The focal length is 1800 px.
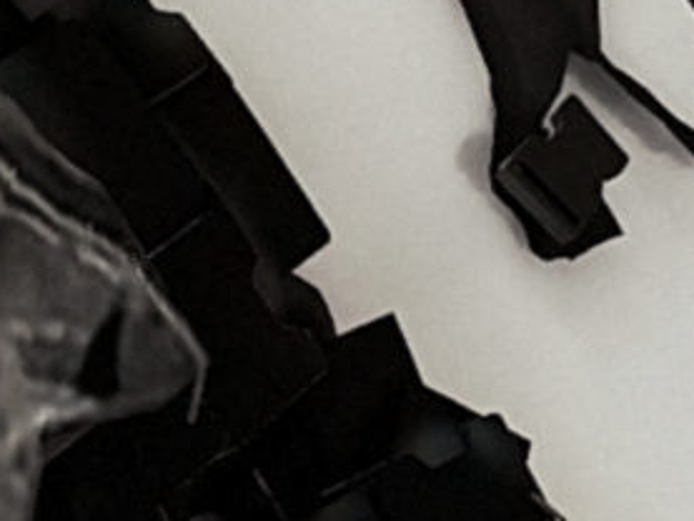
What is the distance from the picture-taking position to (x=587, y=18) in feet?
2.152

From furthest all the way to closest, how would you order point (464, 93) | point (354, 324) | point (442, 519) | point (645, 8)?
point (645, 8) > point (464, 93) > point (354, 324) > point (442, 519)

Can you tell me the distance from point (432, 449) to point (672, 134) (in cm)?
23.8

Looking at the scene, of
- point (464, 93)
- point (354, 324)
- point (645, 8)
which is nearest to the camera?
point (354, 324)

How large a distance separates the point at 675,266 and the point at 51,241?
1.176 ft

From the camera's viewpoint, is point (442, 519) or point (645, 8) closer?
point (442, 519)

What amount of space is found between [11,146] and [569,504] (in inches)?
11.65

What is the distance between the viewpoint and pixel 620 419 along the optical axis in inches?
24.08

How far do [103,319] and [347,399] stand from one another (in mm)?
150

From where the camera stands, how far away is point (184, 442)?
15.40 inches

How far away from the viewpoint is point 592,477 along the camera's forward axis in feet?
1.952

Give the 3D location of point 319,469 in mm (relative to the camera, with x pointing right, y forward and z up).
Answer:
(-7, 477, -55)

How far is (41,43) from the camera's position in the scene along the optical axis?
1.460 feet

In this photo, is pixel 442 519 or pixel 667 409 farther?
pixel 667 409

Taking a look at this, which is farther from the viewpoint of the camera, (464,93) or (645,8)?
(645,8)

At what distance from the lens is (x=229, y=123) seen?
498mm

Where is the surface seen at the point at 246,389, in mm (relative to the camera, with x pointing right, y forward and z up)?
(-25, 446, -32)

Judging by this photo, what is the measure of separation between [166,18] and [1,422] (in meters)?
0.201

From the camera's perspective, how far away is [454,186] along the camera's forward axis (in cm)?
60.5

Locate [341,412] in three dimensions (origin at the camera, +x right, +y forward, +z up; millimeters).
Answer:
(-1, 478, -40)

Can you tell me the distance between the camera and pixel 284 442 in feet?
1.615

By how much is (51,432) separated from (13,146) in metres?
0.056

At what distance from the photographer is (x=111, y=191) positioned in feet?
1.442
